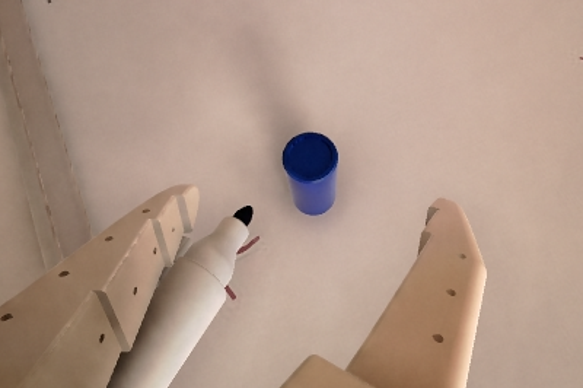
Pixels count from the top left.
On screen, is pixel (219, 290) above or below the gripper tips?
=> Below
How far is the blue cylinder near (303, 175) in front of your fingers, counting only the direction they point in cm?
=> 0.7
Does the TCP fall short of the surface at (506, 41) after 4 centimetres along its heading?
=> Yes
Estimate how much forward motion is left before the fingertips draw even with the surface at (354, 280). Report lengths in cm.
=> 0.8
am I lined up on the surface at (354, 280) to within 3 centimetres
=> No
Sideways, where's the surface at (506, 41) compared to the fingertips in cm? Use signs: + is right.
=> +8.6
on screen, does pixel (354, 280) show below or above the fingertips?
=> Below
